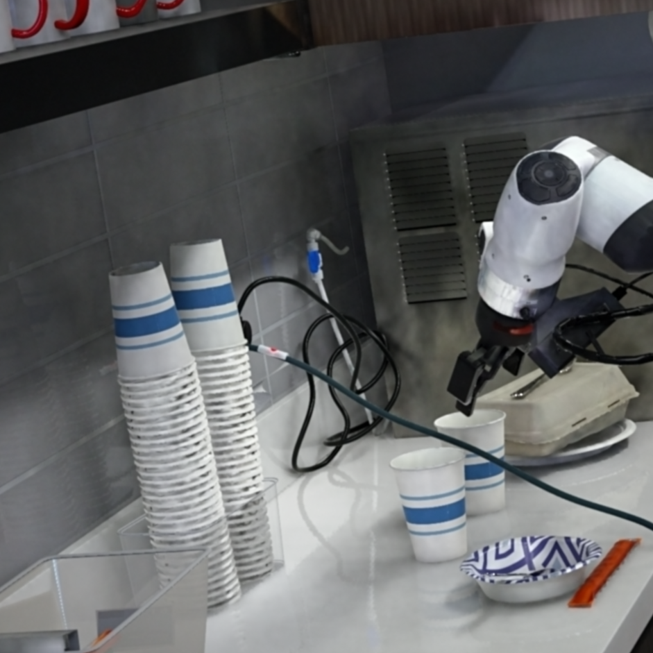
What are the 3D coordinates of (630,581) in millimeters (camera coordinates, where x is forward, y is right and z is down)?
(2359, 323, 271)

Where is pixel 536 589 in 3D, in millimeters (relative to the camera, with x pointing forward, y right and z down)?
(2326, 220, 276)

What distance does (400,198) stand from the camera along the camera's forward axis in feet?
10.19

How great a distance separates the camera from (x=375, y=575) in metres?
2.53

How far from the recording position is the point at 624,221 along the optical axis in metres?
2.35

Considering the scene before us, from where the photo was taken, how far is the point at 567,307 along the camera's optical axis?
2426 millimetres

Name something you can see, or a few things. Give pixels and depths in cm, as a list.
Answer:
- patterned paper cup (434,520): 252.8 cm

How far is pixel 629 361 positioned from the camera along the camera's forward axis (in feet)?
7.53

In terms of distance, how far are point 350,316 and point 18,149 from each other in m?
0.84

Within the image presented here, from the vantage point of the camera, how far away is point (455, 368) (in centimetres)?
246.3

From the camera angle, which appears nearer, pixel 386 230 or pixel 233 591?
pixel 233 591

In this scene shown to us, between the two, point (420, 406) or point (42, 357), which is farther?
point (420, 406)

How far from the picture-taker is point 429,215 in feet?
10.15

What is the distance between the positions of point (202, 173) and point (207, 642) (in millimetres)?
722

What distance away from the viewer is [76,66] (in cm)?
181.7

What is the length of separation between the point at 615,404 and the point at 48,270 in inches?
33.80

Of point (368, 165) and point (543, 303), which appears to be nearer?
point (543, 303)

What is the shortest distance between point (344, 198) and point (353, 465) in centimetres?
47.3
